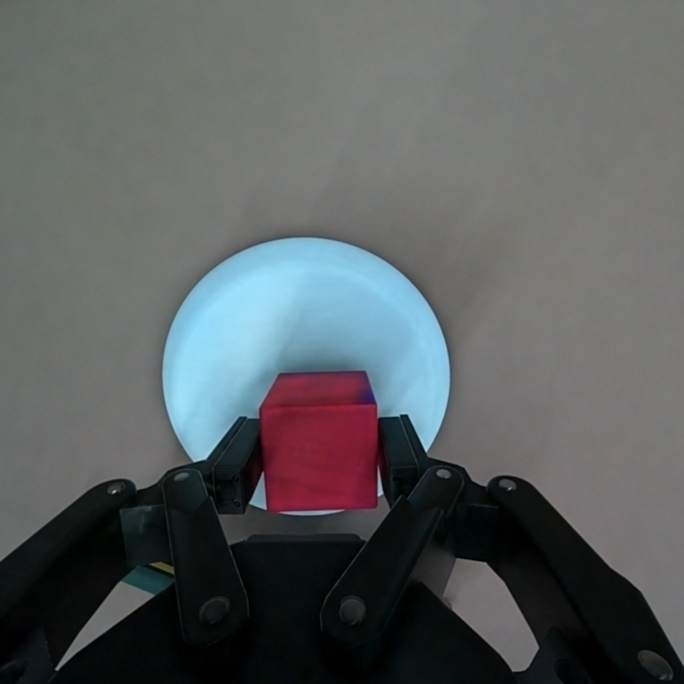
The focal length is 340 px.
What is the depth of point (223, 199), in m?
0.199
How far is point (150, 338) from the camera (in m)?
0.214
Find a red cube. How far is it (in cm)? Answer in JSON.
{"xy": [311, 460], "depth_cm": 14.4}
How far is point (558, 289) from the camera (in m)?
0.213
